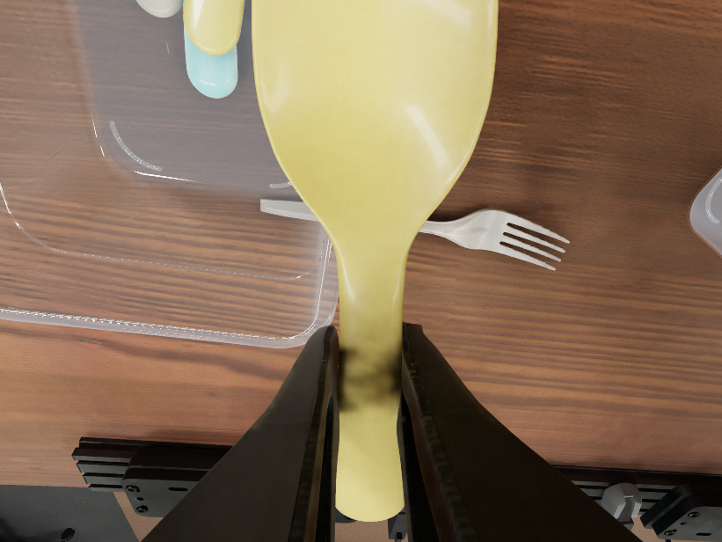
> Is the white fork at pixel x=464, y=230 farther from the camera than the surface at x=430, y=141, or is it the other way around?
Of the pair the white fork at pixel x=464, y=230 and the surface at x=430, y=141, the one farther out is the white fork at pixel x=464, y=230.
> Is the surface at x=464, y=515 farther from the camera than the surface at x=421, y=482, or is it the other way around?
Of the pair the surface at x=464, y=515 and the surface at x=421, y=482, the one farther out is the surface at x=421, y=482.
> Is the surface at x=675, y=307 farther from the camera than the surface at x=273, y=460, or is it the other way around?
Of the pair the surface at x=675, y=307 and the surface at x=273, y=460, the one farther out is the surface at x=675, y=307.
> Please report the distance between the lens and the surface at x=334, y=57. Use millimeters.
Looking through the camera, the surface at x=334, y=57 is about 60 millimeters away.
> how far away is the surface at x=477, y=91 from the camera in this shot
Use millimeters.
The distance between the lens and the surface at x=477, y=91 is 59 millimeters.
